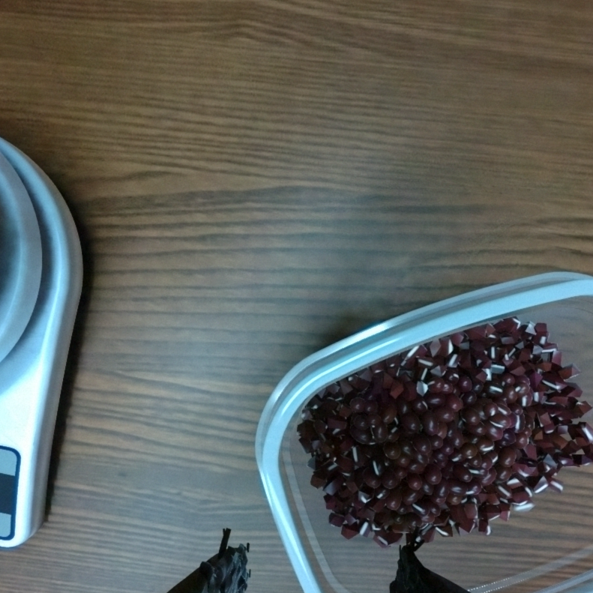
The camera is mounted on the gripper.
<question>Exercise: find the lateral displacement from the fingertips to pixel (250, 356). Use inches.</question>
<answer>Left 1.4 inches.</answer>
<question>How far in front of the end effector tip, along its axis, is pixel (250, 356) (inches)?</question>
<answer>4.4 inches.</answer>
